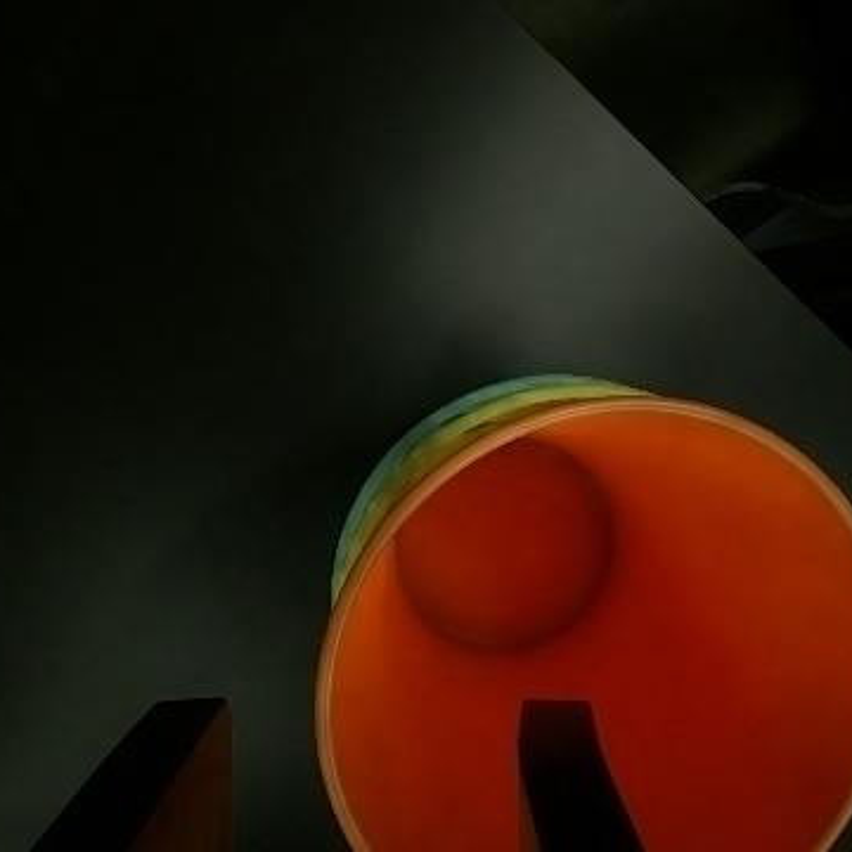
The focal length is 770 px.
Q1. How far the fingers are from the spot at pixel (x=583, y=341)? Round it.
A1. 6 inches

Q2. How far the fingers are from the spot at pixel (x=242, y=207)? Round it.
A2. 7 inches

